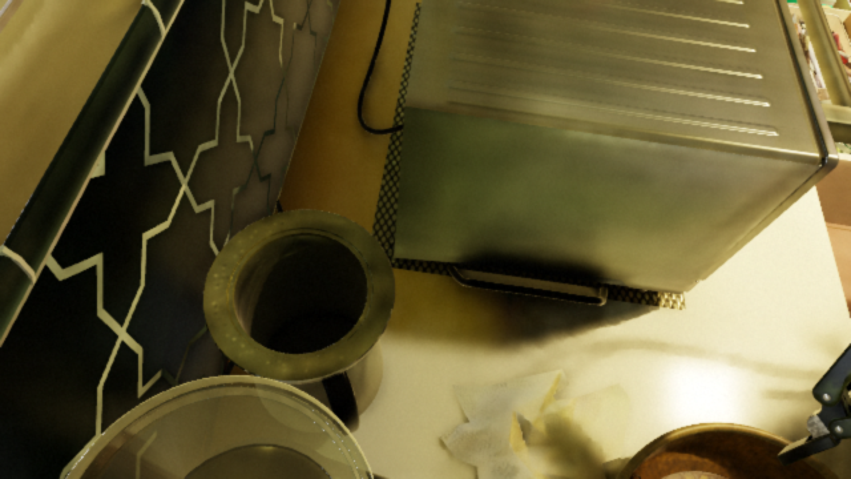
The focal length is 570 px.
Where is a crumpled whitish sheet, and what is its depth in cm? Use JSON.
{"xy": [577, 449], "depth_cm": 52.8}
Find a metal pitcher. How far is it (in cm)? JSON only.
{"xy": [273, 319], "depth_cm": 53.0}
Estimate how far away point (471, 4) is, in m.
0.45
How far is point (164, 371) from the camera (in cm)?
40.2
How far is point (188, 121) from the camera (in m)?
0.38
